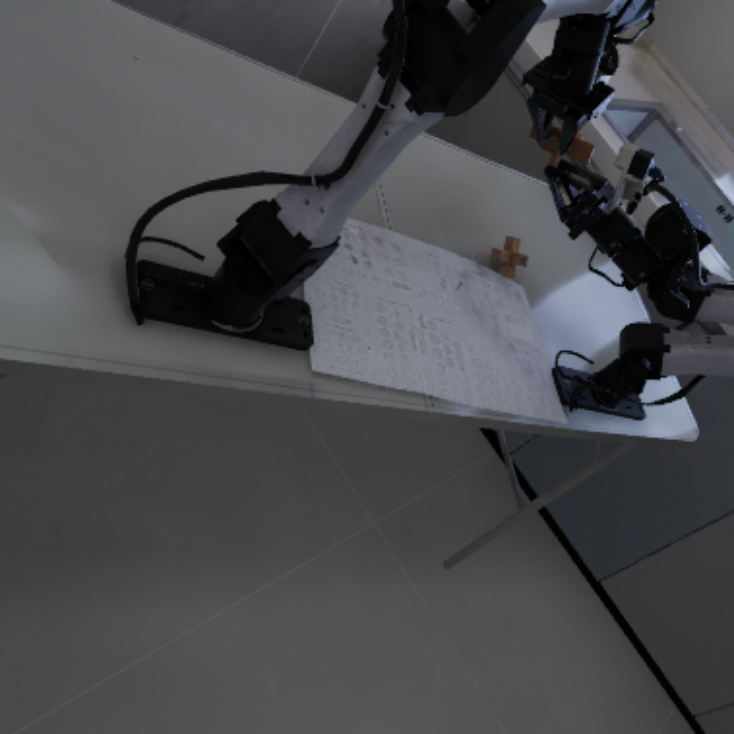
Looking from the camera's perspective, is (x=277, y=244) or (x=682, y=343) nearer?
(x=277, y=244)

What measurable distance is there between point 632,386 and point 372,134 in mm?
618

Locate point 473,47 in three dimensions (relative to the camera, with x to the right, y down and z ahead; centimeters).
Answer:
(8.7, -26.6, 58.9)

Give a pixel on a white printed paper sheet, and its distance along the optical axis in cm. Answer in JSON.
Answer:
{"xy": [390, 277], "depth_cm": 104.6}

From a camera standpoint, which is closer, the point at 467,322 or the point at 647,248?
the point at 647,248

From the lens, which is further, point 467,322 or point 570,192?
point 467,322

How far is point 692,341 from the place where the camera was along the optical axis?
102.9cm

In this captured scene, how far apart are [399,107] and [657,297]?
0.50 m

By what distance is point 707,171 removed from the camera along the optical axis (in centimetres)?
176.4

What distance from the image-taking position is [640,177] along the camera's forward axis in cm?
90.0

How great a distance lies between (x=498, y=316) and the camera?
113.5 centimetres

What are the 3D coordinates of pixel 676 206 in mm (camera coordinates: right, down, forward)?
(379, -199, 841)

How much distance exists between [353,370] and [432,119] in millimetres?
346

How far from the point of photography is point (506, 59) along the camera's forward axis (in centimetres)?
61.3

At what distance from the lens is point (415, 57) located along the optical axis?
61.9 cm

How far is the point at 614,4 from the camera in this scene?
698mm

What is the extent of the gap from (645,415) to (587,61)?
2.046 feet

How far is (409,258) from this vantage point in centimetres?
109.3
